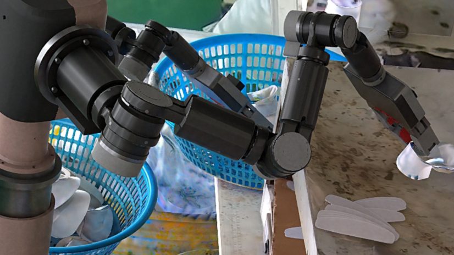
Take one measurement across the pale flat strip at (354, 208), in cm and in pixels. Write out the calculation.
Actual size ≈ 12.0 cm
Edge pixels: (326, 196), (385, 221)
Apparent size = sqrt((385 - 326)^2 + (221 - 196)^2) = 64 px
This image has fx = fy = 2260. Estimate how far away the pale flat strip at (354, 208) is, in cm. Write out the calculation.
Distance from the camera = focal length * actual size / apparent size = 2260 * 12.0 / 64 = 423.8 cm
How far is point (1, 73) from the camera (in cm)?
424.6
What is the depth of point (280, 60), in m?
5.23
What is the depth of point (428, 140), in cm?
427.0
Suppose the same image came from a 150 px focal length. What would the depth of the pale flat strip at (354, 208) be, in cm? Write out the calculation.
Distance from the camera = focal length * actual size / apparent size = 150 * 12.0 / 64 = 28.1 cm
